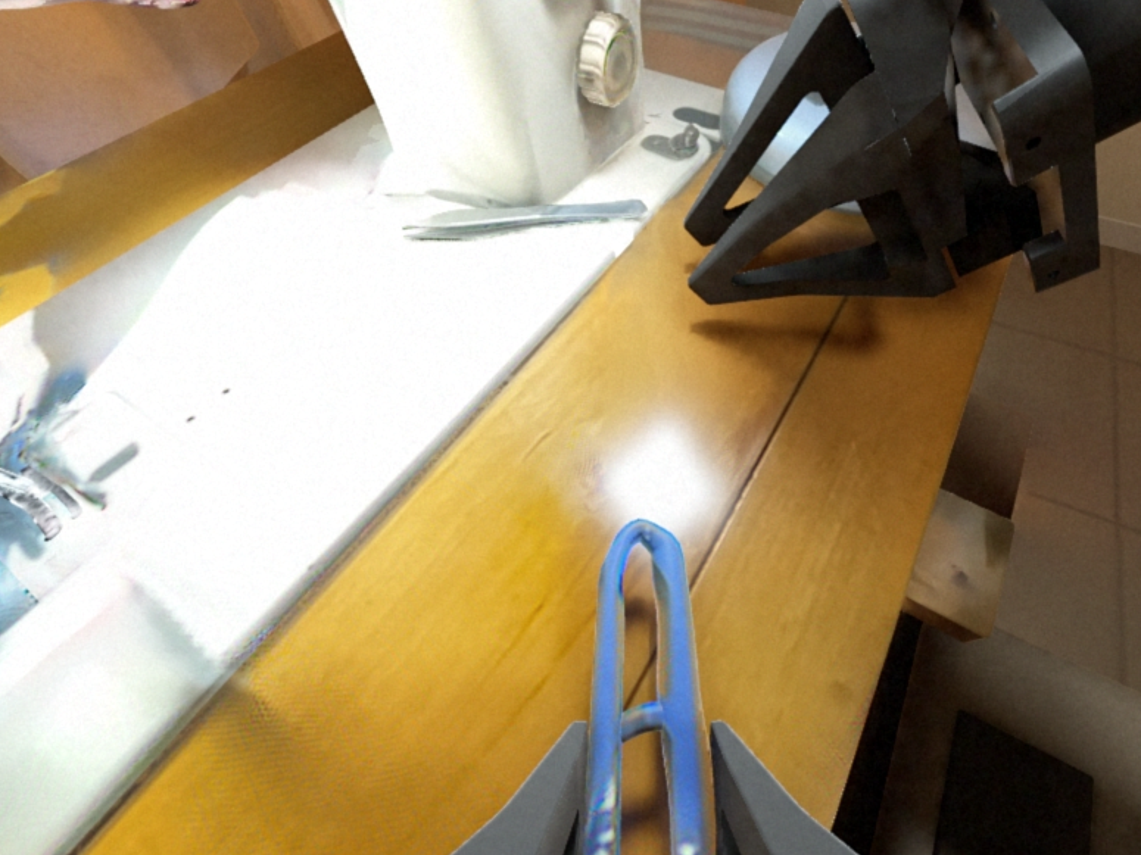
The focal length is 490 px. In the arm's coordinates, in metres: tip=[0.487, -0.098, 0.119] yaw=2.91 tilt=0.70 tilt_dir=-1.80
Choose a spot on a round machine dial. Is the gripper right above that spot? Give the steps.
Round machine dial: pixel (605, 74)
Going straight down, the gripper lands at: (648, 743)
Error right in the picture: about -0.015 m
Error up in the picture: about 0.228 m
Picture right, in the arm's axes = (cos(yaw), sin(yaw)) = (cos(2.91), sin(2.91)) = (-0.973, 0.230)
Picture up, in the arm's axes = (-sin(yaw), cos(yaw)) = (-0.230, -0.973)
Move = error right * picture right + error up * picture up = -0.015 * (-0.973, 0.230) + 0.228 * (-0.230, -0.973) = (-0.038, -0.225) m
Goal = tip + move = (0.487, -0.098) + (-0.038, -0.225) = (0.449, -0.323) m
Length of the move = sqrt((-0.038)^2 + (-0.225)^2) = 0.228 m
Lined up (within 0.02 m)? 0.228 >= 0.02, so no
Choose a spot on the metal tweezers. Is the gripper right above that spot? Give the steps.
Metal tweezers: pixel (489, 220)
Going straight down, the gripper lands at: (648, 743)
Error right in the picture: about -0.065 m
Error up in the picture: about 0.188 m
Picture right, in the arm's axes = (cos(yaw), sin(yaw)) = (cos(2.91), sin(2.91)) = (-0.973, 0.230)
Picture up, in the arm's axes = (-sin(yaw), cos(yaw)) = (-0.230, -0.973)
Move = error right * picture right + error up * picture up = -0.065 * (-0.973, 0.230) + 0.188 * (-0.230, -0.973) = (0.020, -0.198) m
Goal = tip + move = (0.487, -0.098) + (0.020, -0.198) = (0.507, -0.296) m
Length of the move = sqrt(0.020^2 + (-0.198)^2) = 0.199 m
Lined up (within 0.02 m)? 0.199 >= 0.02, so no
